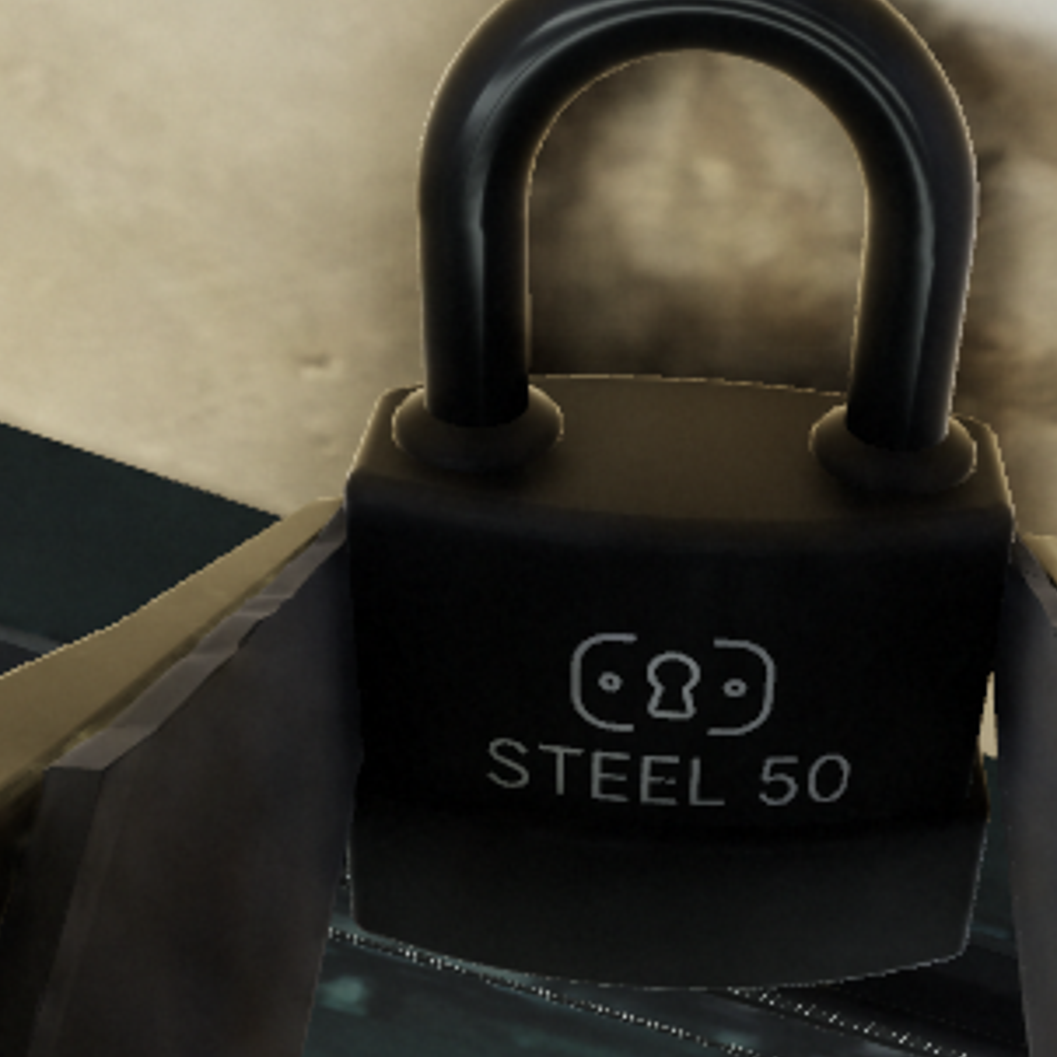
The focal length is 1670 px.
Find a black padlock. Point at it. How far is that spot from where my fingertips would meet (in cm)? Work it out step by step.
Where the fingertips would meet: pixel (673, 504), depth ≈ 14.5 cm
Black padlock: pixel (722, 764), depth ≈ 13.8 cm
Forward = object depth - fingertip depth = 13.8 - 14.5 = -0.7 cm
Right of the fingertips ≈ 0.4 cm
Down from the fingertips ≈ 2.1 cm
Distance = √(forward² + right² + down²) = √((-0.7)² + 0.4² + 2.1²) = 2.2 cm
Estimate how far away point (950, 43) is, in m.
0.132
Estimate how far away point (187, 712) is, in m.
0.100
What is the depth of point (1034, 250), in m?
0.142
